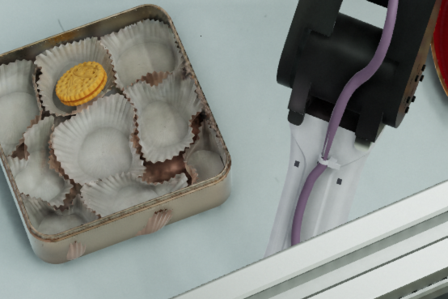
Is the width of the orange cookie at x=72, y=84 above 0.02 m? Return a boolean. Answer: true
